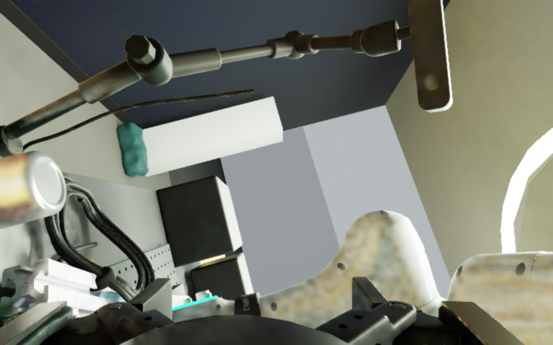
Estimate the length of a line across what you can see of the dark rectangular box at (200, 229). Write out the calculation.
Physical size: about 18.8 cm
Opposite edges: (189, 181), (208, 258)
Size in pixels = sqrt((208 - 189)^2 + (258 - 181)^2) = 79 px
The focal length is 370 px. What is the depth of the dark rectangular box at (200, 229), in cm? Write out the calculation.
Depth = focal length * physical size / size in pixels = 370 * 18.8 / 79 = 88.1 cm
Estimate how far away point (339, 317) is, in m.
0.107
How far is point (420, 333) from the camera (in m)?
0.122
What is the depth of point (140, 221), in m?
0.728
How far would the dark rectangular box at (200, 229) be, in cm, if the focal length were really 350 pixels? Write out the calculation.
Depth = focal length * physical size / size in pixels = 350 * 18.8 / 79 = 83.3 cm
